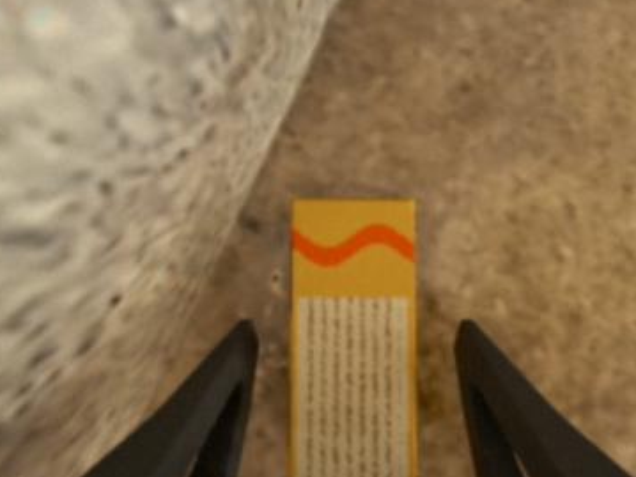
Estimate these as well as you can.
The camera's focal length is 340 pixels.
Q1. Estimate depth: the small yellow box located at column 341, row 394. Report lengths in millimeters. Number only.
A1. 85

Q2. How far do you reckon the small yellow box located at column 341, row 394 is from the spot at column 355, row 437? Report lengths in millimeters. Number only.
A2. 11

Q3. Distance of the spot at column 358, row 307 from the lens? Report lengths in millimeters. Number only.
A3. 84

